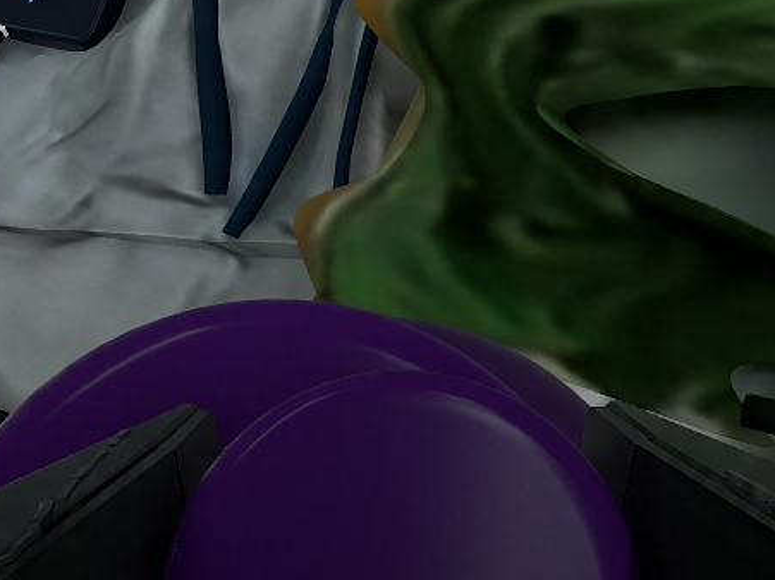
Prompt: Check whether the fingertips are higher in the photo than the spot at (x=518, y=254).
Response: no

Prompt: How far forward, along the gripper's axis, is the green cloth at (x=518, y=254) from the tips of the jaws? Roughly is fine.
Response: 27 cm

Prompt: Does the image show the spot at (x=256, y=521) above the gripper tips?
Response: no

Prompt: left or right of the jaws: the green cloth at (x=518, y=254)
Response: right

